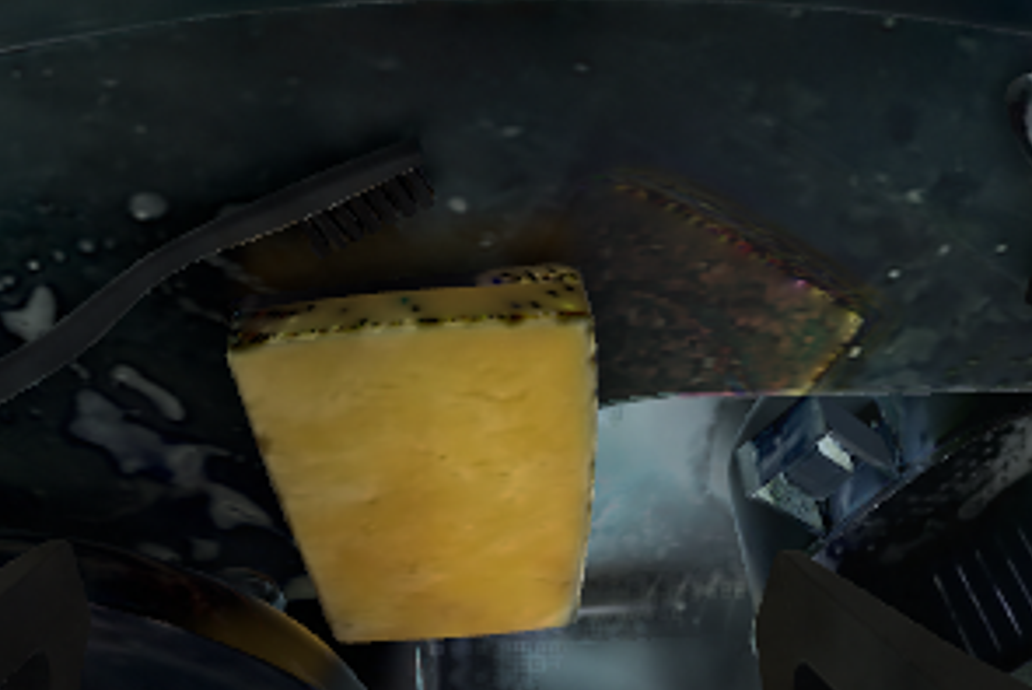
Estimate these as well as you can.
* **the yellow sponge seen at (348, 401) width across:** 75 mm
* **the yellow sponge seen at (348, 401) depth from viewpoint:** 197 mm
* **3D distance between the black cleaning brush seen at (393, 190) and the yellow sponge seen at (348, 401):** 47 mm
